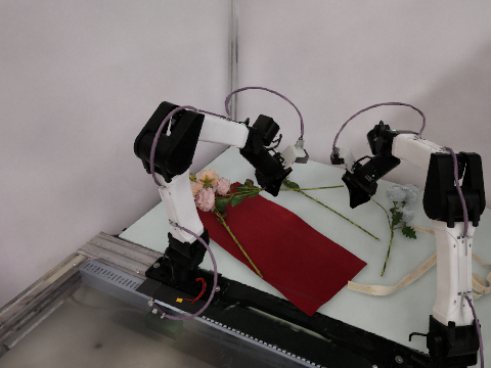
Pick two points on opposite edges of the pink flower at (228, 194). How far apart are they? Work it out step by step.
Real size ≈ 8.7 cm
Endpoints: (221, 178), (233, 206)
Size in pixels = sqrt((233 - 221)^2 + (206 - 178)^2) = 30 px
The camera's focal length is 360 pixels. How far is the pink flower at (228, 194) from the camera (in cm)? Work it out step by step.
Depth = focal length * real size / size in pixels = 360 * 8.7 / 30 = 104.4 cm
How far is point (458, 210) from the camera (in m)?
0.669
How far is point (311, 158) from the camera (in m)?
1.544
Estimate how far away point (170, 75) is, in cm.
112.8
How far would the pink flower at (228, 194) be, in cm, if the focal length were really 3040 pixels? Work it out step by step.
Depth = focal length * real size / size in pixels = 3040 * 8.7 / 30 = 881.6 cm
